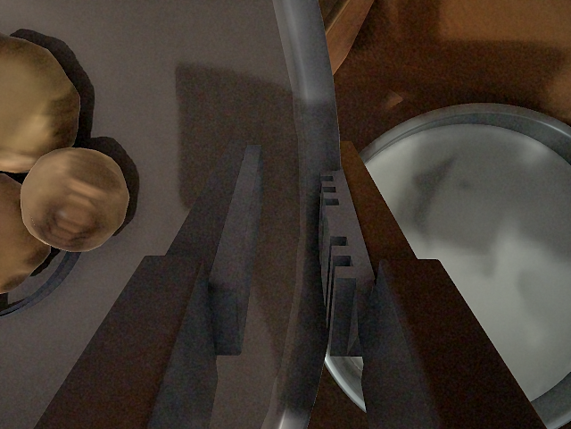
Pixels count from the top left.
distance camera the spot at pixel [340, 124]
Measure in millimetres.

Approximately 441 mm.

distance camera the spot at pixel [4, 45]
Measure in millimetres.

Approximately 125 mm.

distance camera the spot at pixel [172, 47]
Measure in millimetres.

Approximately 123 mm.

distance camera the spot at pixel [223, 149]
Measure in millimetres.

Approximately 117 mm.

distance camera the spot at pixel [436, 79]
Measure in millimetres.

Approximately 380 mm.

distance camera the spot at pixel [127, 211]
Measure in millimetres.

Approximately 152 mm.

